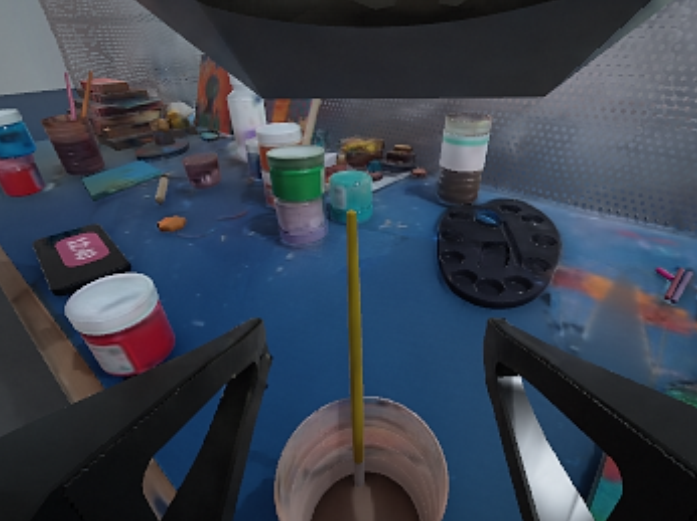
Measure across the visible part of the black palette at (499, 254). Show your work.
Physical size ≈ 13.6 cm
Endpoints: (437, 254), (560, 254)
Size in pixels = 560 - 437 = 123 px
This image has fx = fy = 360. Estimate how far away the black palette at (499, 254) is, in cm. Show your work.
Depth = focal length * physical size / size in pixels = 360 * 13.6 / 123 = 39.8 cm
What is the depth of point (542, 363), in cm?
7.6
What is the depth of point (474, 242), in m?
0.427
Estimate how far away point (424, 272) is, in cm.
39.5
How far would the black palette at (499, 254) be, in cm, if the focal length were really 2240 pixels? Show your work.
Depth = focal length * physical size / size in pixels = 2240 * 13.6 / 123 = 247.7 cm
